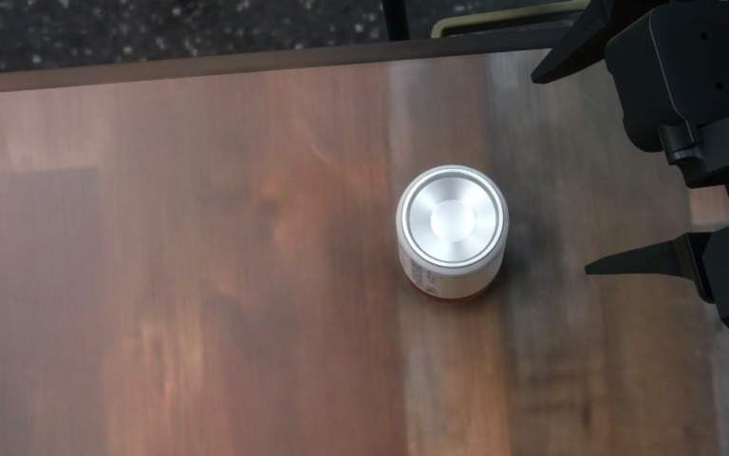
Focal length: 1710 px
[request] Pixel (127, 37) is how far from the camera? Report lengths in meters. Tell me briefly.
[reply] The camera's distance to pixel (127, 37) comes out to 1.644 m.
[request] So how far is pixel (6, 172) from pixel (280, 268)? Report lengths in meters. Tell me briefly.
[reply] The distance from pixel (6, 172) to pixel (280, 268) is 0.154 m.
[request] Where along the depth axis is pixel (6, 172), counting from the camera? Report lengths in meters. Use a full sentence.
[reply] From where the picture was taken, pixel (6, 172) is about 0.898 m away.
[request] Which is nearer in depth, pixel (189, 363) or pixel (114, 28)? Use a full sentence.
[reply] Between pixel (189, 363) and pixel (114, 28), the one more in the foreground is pixel (189, 363).
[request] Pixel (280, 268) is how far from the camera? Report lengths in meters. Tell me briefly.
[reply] Looking through the camera, pixel (280, 268) is about 0.881 m away.
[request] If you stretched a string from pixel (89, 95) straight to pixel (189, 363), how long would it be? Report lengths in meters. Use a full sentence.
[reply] Taking depth into account, pixel (89, 95) and pixel (189, 363) are 0.153 m apart.
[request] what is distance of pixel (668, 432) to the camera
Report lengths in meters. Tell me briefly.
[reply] Pixel (668, 432) sits 0.856 m from the camera.
